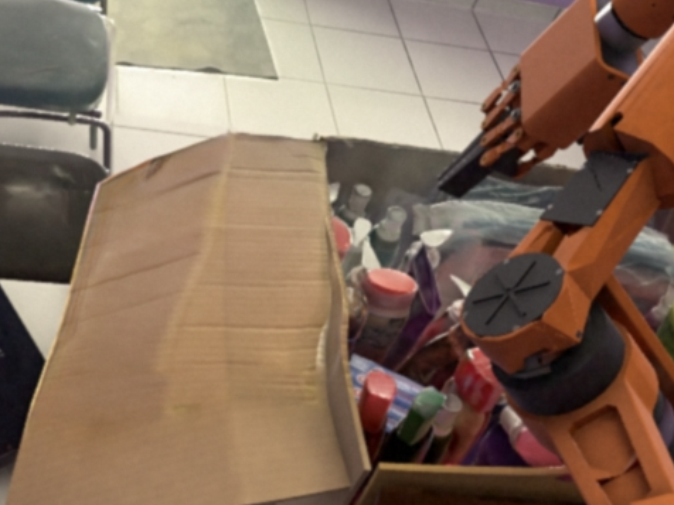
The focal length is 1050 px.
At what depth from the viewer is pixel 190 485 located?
82.1cm

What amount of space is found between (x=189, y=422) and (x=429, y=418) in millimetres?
191

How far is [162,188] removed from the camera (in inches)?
39.26

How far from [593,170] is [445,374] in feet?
1.542

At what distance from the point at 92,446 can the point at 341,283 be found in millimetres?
248

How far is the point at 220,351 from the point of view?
89.5cm

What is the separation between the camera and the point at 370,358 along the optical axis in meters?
1.039

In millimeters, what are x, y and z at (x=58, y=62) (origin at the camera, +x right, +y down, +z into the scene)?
(-601, -408, 2209)

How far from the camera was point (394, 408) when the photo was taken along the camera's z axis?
0.941 meters

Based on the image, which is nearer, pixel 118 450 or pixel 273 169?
pixel 118 450

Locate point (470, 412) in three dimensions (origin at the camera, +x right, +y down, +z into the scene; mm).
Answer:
(113, 136, 938)

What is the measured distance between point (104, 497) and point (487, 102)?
429 mm

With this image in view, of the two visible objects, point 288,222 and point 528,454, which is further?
point 288,222

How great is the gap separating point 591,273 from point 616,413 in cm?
6.7

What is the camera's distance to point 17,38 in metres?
2.224

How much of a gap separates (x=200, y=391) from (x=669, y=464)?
456 mm

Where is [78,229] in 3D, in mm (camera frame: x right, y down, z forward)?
(-468, -40, 1879)

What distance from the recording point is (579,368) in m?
0.521

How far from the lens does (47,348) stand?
41.43 inches

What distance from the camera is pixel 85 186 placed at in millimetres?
1981
